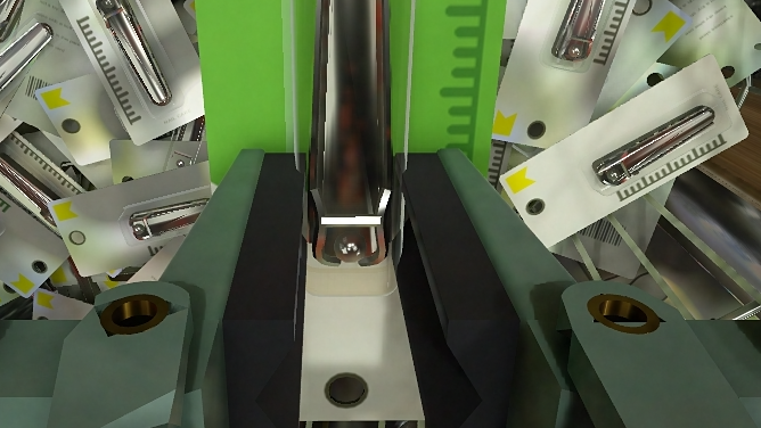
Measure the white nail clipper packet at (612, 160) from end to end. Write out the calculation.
Actual span ≈ 12.1 cm
Opposite edges: (519, 214), (731, 93)
Apparent span = √((731 - 519)² + (214 - 93)²) = 244 px
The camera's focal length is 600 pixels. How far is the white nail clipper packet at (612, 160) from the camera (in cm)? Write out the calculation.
Depth = focal length × actual span / apparent span = 600 × 12.1 / 244 = 29.8 cm
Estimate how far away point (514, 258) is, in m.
0.073
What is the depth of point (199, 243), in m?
0.076
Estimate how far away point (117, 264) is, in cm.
36.6
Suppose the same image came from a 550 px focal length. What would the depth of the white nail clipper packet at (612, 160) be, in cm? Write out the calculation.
Depth = focal length × actual span / apparent span = 550 × 12.1 / 244 = 27.3 cm
